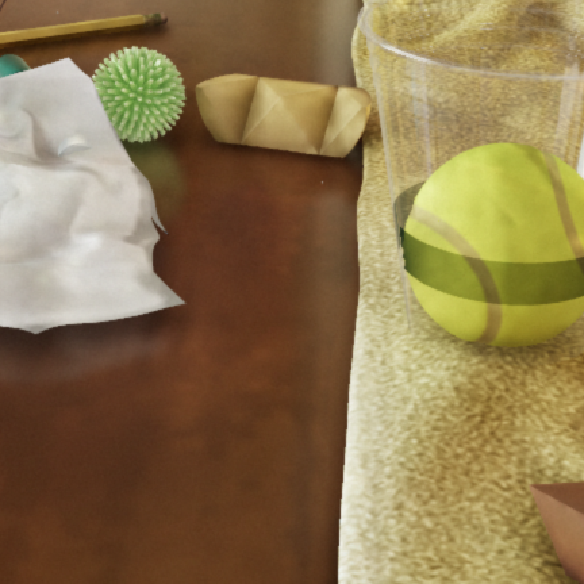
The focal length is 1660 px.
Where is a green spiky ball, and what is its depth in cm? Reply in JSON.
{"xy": [143, 76], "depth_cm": 68.6}
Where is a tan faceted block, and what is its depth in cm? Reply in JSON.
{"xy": [231, 96], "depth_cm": 70.2}
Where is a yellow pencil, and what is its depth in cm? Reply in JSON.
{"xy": [108, 23], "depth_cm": 83.4}
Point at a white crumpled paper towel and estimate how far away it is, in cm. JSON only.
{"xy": [50, 239], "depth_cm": 58.0}
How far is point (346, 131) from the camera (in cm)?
68.7
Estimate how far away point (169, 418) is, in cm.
49.3
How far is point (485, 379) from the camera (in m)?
0.50
